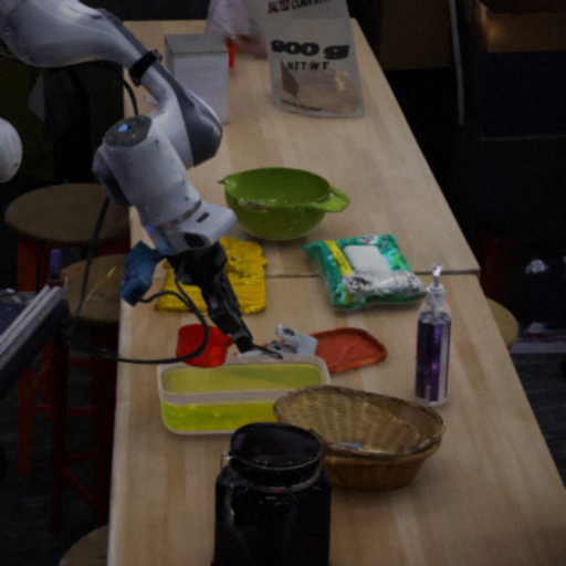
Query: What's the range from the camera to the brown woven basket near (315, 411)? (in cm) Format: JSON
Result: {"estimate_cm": 225}
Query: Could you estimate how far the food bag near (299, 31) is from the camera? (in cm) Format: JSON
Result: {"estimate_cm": 352}
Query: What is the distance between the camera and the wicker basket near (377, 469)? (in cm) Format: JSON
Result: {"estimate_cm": 212}
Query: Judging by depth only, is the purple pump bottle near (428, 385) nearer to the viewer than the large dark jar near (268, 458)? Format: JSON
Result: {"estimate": false}
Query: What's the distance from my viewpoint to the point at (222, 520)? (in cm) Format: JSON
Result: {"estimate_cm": 194}
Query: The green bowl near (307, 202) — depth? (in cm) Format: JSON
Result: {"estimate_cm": 286}
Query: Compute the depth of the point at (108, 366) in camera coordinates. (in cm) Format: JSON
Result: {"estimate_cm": 343}
